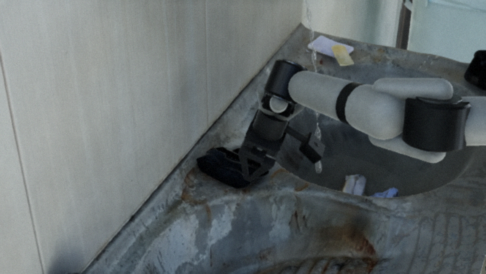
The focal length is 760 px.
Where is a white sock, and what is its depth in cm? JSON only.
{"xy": [356, 184], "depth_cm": 181.0}
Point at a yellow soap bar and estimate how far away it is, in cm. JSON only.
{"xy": [342, 58], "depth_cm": 186.2}
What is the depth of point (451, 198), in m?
1.473
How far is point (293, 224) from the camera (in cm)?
152.1
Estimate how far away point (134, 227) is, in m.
1.372
